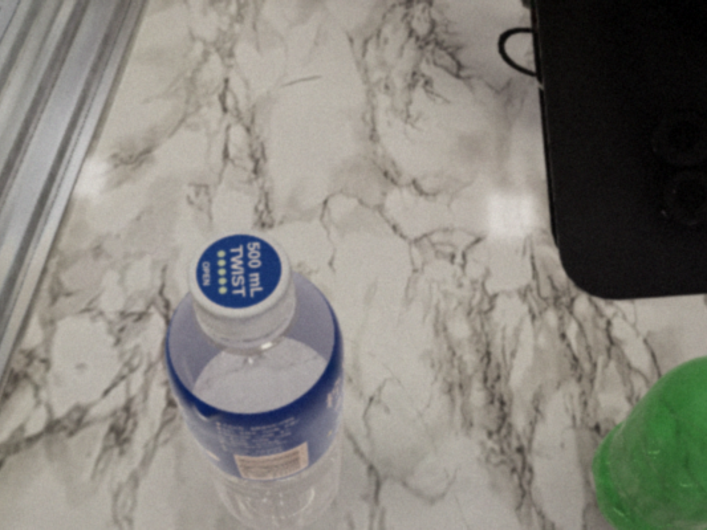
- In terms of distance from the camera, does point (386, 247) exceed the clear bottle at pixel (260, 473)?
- yes
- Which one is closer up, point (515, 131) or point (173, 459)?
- Point (173, 459), it seems.
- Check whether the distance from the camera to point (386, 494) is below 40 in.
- yes
